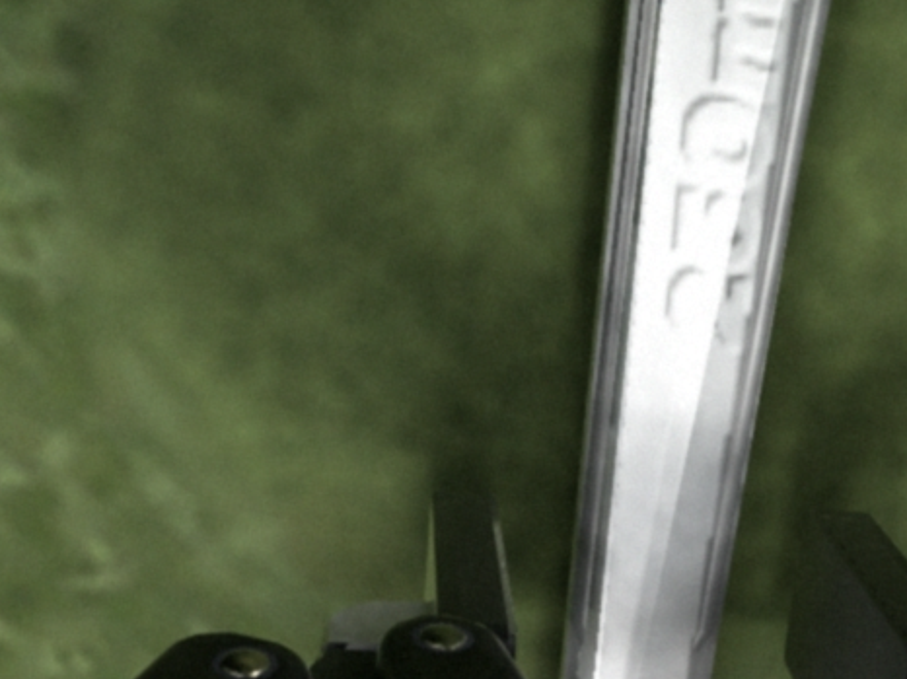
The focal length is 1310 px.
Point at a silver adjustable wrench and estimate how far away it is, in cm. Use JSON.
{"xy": [754, 28], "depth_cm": 14.9}
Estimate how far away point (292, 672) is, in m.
0.119
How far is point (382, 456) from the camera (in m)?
0.177
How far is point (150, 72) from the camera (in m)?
0.163
